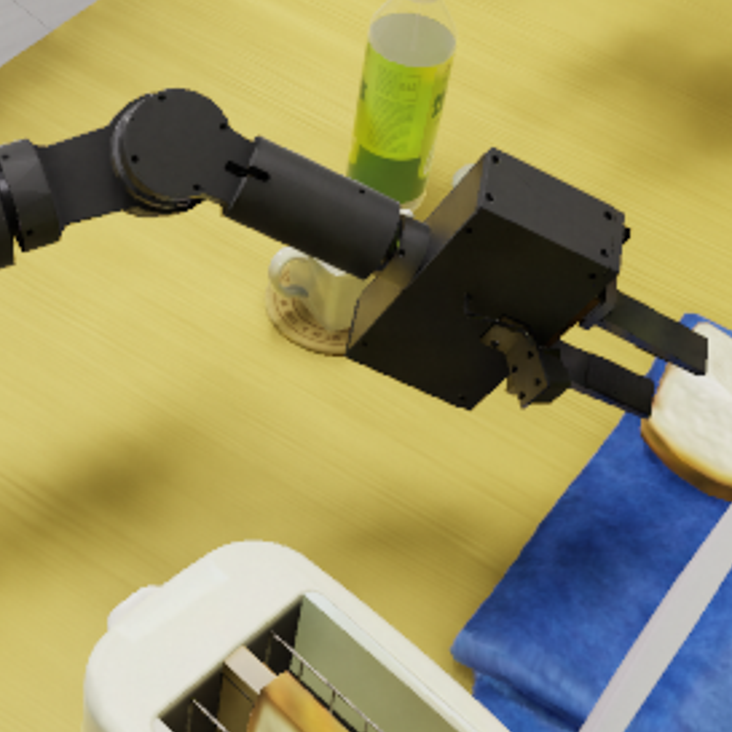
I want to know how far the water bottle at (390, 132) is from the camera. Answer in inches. 44.3
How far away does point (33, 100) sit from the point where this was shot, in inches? 48.4
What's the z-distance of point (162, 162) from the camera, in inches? 31.5
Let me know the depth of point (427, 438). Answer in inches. 41.5
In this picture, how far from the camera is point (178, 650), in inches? 29.0
